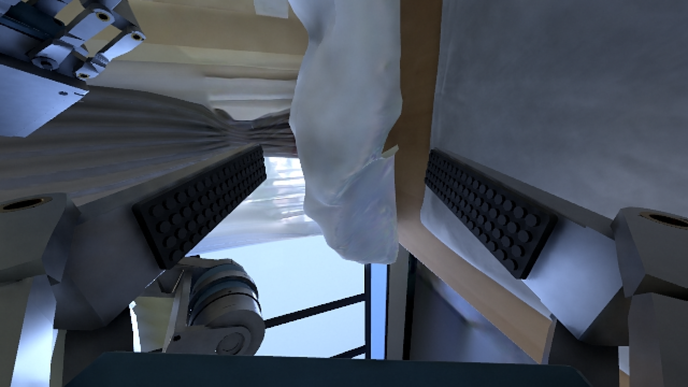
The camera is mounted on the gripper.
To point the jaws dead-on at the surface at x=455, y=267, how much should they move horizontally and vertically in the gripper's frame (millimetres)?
right by 151, down by 174
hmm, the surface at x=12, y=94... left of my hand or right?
left
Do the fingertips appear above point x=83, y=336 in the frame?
yes
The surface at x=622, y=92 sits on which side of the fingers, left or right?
right
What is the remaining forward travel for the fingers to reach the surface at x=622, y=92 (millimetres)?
8
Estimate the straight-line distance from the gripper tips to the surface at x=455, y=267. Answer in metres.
0.24
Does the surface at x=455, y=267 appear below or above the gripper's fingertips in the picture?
below
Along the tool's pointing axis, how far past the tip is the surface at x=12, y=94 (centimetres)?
2
